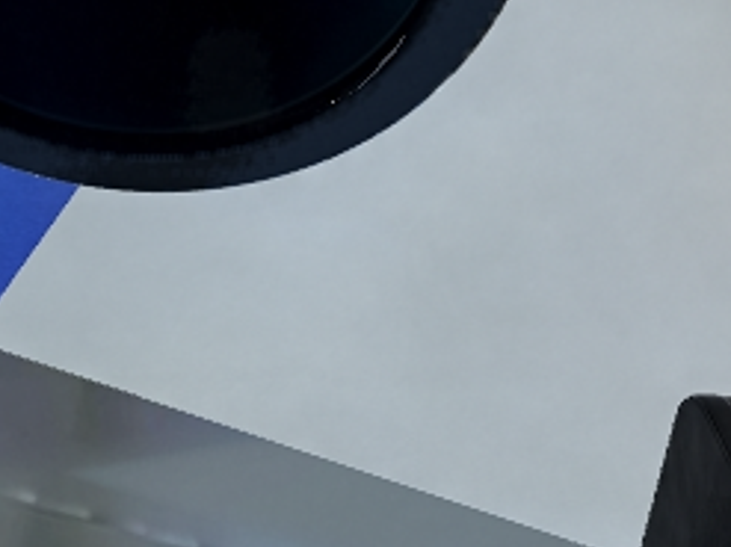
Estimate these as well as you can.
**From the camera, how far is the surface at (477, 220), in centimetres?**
Around 33.0 centimetres

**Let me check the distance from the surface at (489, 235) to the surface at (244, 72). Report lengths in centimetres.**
Around 16.5 centimetres

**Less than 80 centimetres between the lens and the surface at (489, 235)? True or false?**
True

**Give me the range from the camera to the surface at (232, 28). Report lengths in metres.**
Around 0.188 metres

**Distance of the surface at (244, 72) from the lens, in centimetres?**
Around 18.0 centimetres

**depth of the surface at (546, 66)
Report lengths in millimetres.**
Around 288 millimetres

